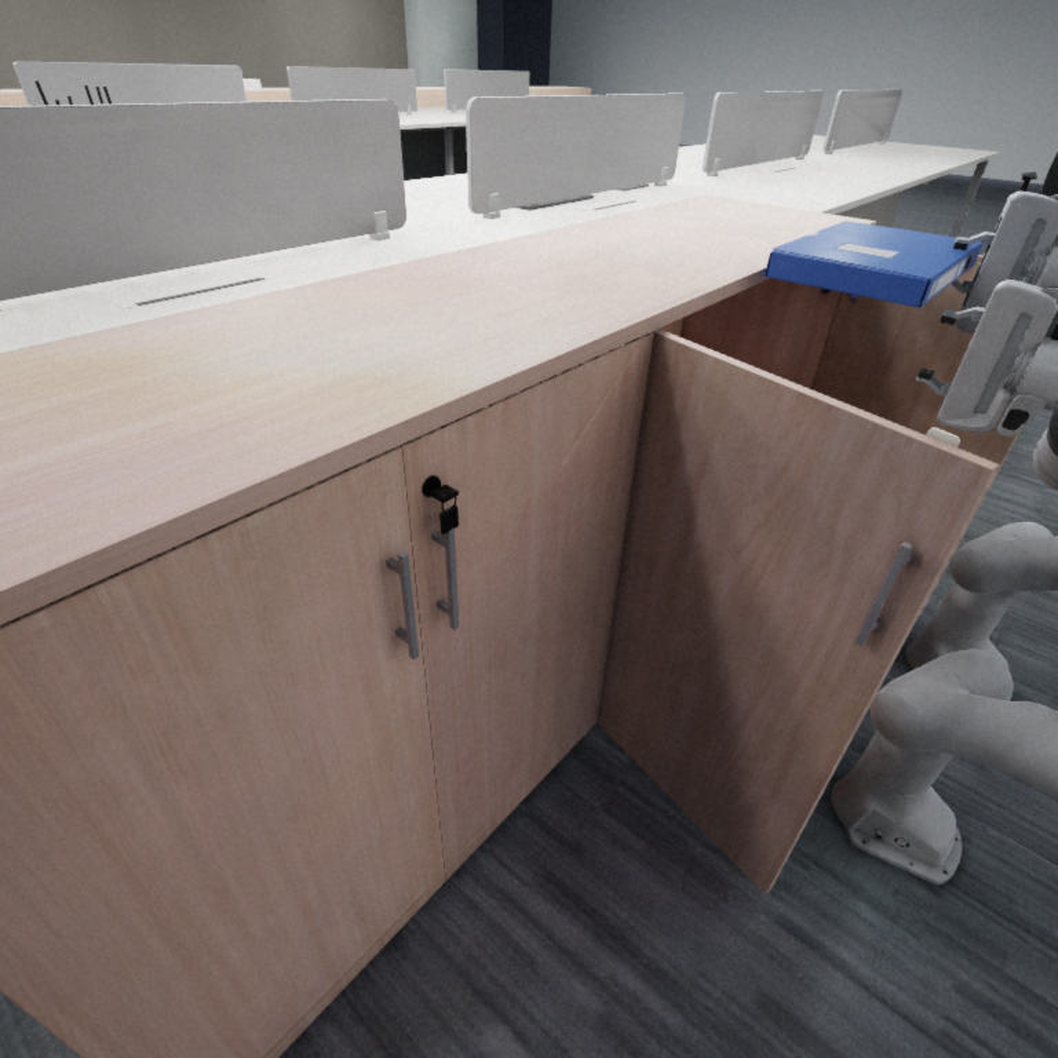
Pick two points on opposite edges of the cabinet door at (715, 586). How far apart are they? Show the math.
True size ≈ 42.2 cm
Edges: (624, 537), (884, 677)
Size in the image = sqrt((884 - 624)^2 + (677 - 537)^2) = 295 px
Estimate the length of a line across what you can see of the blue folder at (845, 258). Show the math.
True size ≈ 27.2 cm
Edges: (775, 247), (960, 276)
Size in the image = sqrt((960 - 775)^2 + (276 - 247)^2) = 187 px
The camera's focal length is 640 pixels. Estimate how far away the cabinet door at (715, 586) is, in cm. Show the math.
Depth = focal length * true size / size in the image = 640 * 42.2 / 295 = 91.6 cm
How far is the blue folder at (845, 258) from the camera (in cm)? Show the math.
Depth = focal length * true size / size in the image = 640 * 27.2 / 187 = 93.1 cm
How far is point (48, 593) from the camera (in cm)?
39.8
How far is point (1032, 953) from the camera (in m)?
1.04
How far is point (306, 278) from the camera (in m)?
1.39
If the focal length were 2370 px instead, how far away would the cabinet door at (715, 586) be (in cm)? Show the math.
Depth = focal length * true size / size in the image = 2370 * 42.2 / 295 = 339.0 cm
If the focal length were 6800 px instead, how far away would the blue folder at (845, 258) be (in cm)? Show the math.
Depth = focal length * true size / size in the image = 6800 * 27.2 / 187 = 989.1 cm
